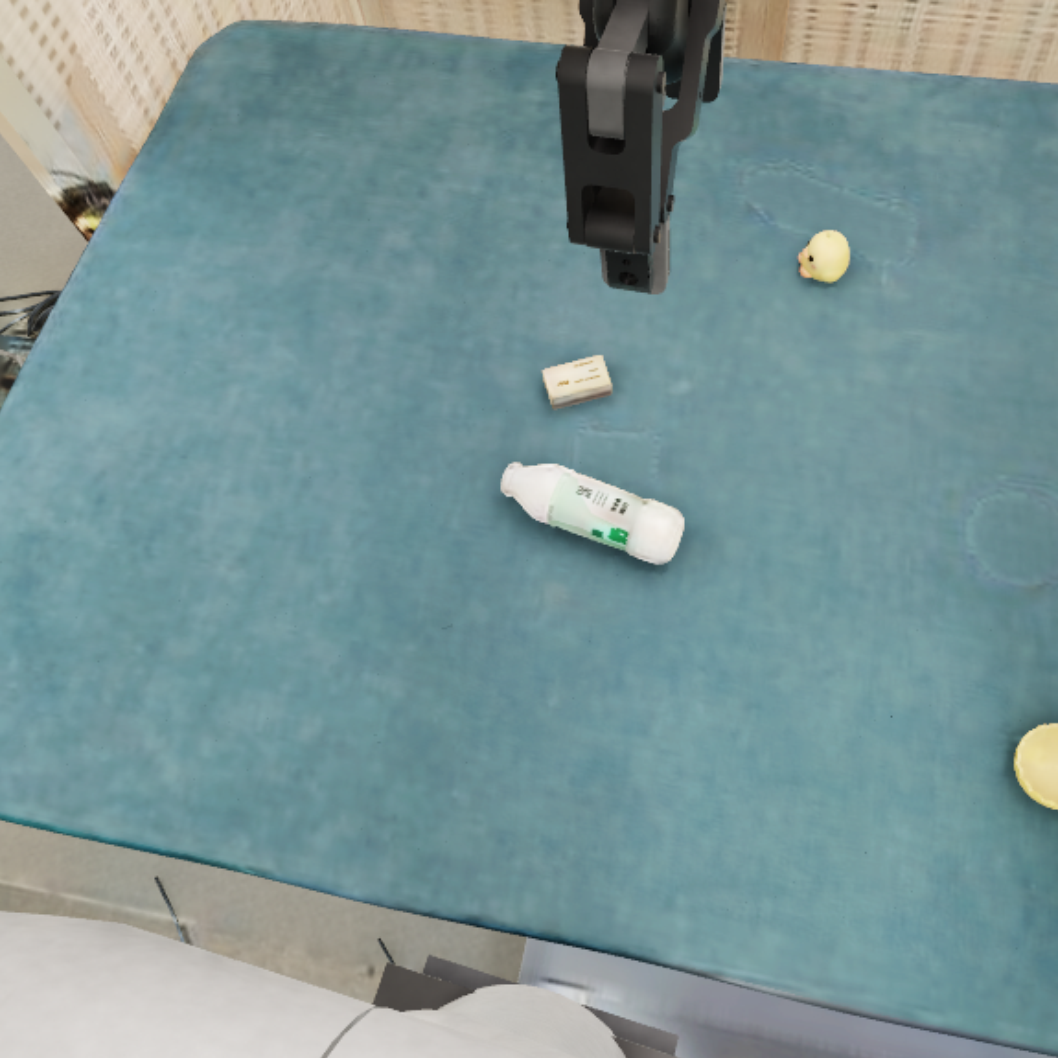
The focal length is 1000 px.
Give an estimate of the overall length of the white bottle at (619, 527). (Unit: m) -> 0.119
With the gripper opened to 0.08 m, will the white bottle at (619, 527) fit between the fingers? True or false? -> true
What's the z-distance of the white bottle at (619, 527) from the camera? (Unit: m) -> 0.618
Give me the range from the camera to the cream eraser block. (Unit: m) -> 0.690
